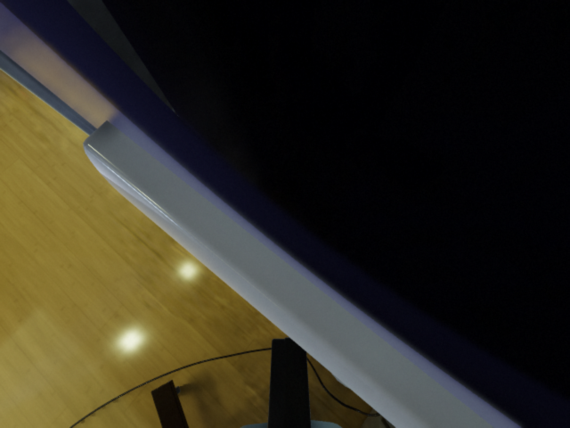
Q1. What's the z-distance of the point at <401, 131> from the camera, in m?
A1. ~0.179 m

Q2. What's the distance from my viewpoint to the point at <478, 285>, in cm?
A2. ~28.5 cm

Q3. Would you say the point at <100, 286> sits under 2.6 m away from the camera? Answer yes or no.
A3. yes

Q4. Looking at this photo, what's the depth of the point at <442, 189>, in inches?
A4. ~7.8 in

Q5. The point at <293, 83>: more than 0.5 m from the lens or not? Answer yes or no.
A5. no

